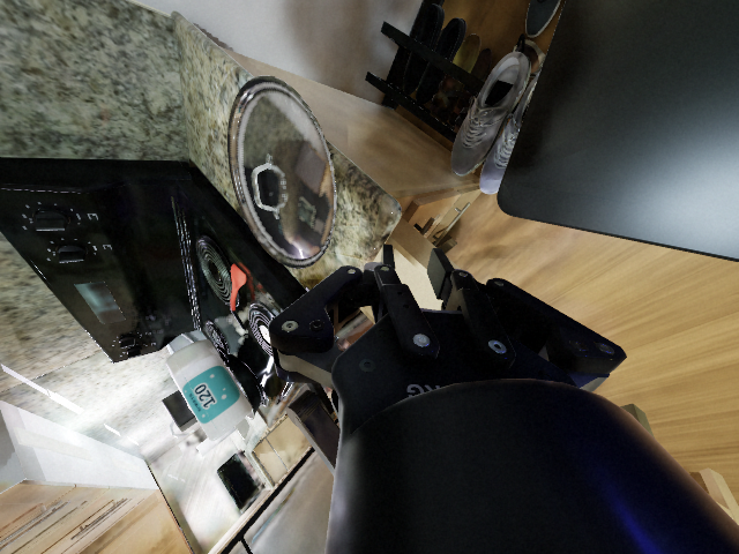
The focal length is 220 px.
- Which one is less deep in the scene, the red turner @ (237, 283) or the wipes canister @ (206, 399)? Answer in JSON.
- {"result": "red turner"}
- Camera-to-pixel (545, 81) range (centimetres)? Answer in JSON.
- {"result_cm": 16.8}
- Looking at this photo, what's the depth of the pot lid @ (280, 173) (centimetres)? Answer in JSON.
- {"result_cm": 38.0}
